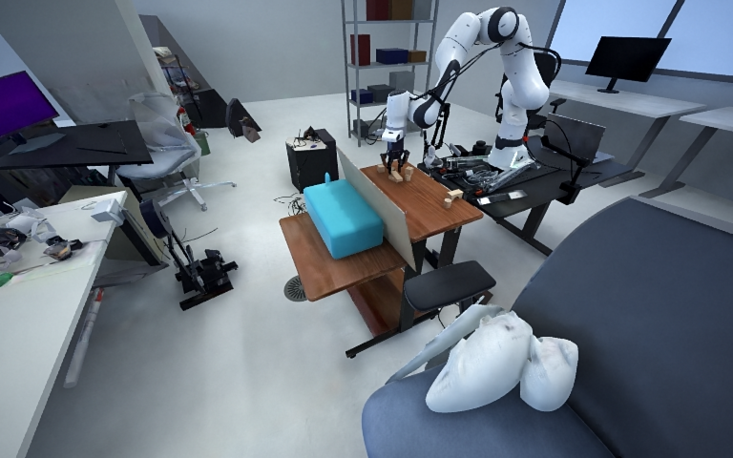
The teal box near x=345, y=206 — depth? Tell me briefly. That's 108.8 cm.
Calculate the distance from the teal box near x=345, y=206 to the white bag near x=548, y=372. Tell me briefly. I get 81.9 cm.
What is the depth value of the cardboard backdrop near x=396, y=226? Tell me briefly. I'd estimate 90.4 cm.
